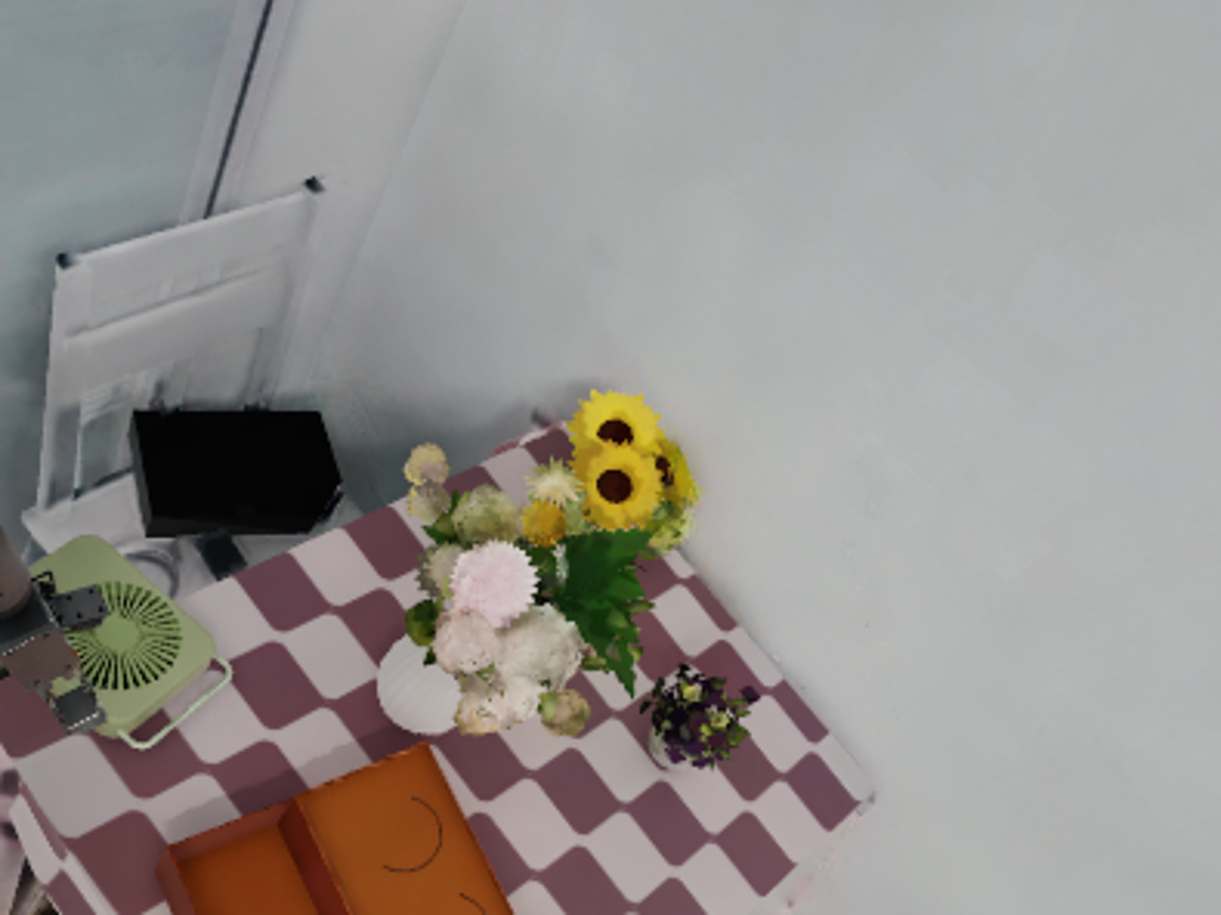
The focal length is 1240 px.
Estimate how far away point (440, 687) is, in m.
1.23
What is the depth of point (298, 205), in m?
1.50
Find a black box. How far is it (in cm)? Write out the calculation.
Location: (196, 493)
Edges: (133, 472), (339, 472)
Apparent size = 339 - 133 = 206 px
Real size ≈ 26.3 cm
Depth = focal length · real size / apparent size = 1240 · 26.3 / 206 = 158.3 cm
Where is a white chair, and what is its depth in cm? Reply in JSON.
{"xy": [112, 511], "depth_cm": 161.5}
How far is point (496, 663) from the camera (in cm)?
103.4
